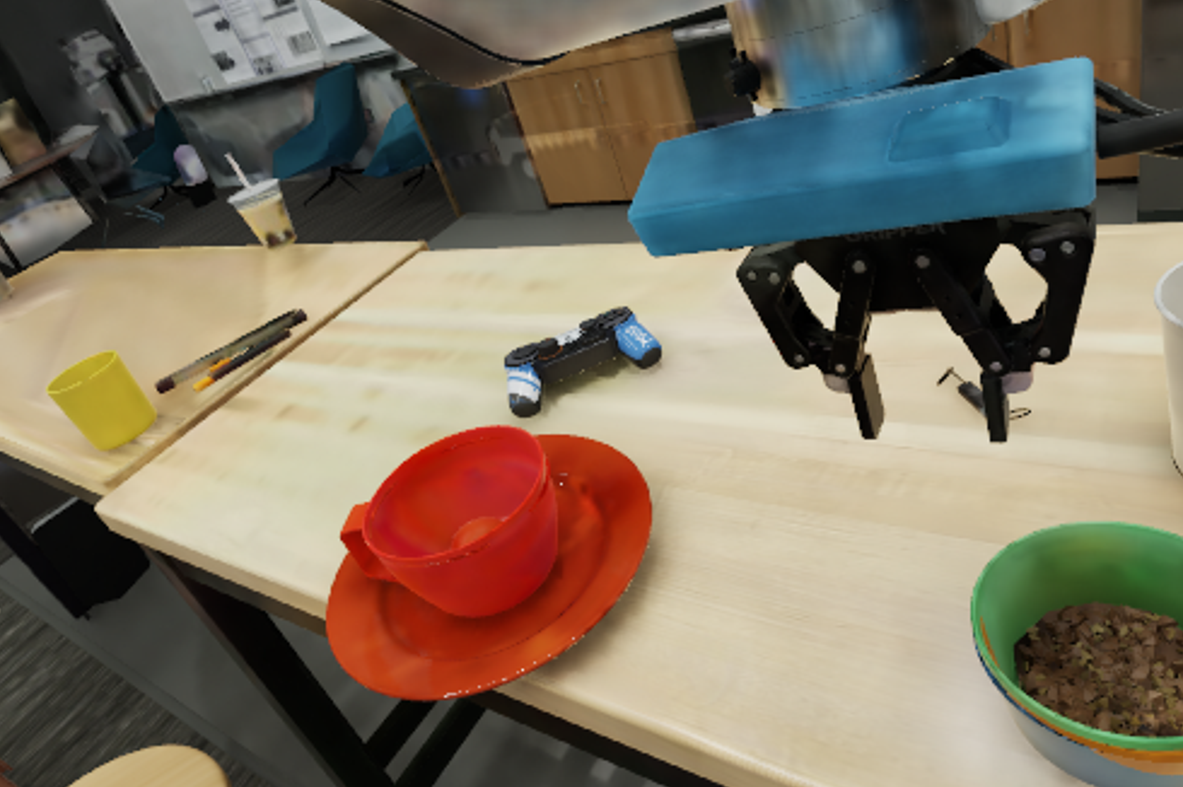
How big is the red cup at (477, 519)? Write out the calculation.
Actual span ≈ 13.3 cm
Edges: (392, 581), (550, 468)
Span in the image = sqrt((550 - 392)^2 + (581 - 468)^2) = 194 px
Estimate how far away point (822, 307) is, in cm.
78.9
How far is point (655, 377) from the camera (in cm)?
78.4
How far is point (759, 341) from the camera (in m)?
0.78
